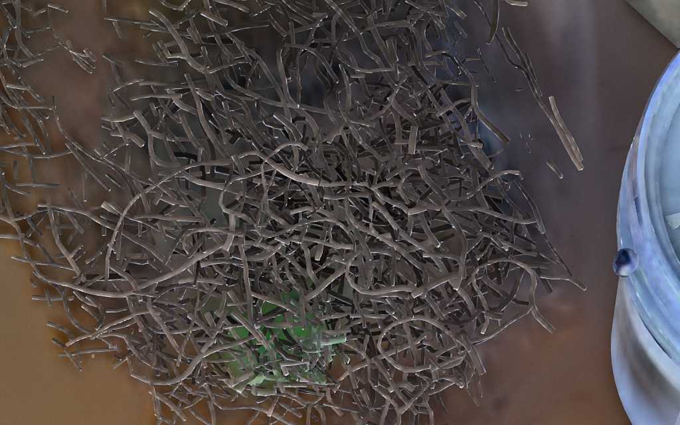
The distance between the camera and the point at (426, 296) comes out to 200 cm.
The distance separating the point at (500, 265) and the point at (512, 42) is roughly 18 cm.
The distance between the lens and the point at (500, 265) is 208 cm.
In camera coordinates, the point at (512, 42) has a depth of 204 cm.
